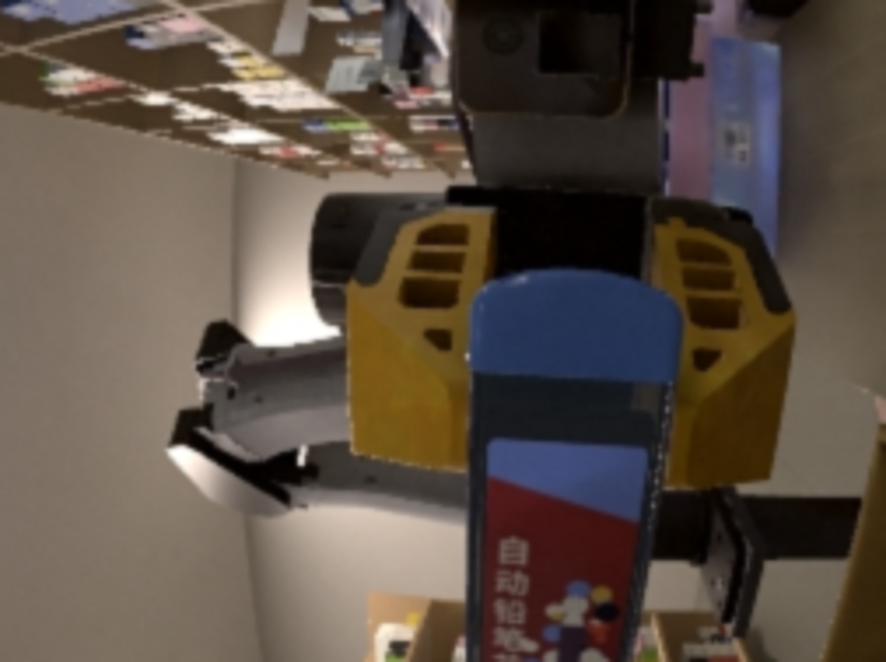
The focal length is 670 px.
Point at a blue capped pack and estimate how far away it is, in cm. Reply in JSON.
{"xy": [583, 488], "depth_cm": 10.1}
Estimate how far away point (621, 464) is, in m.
0.099
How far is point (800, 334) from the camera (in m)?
0.387
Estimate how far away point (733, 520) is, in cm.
48.9
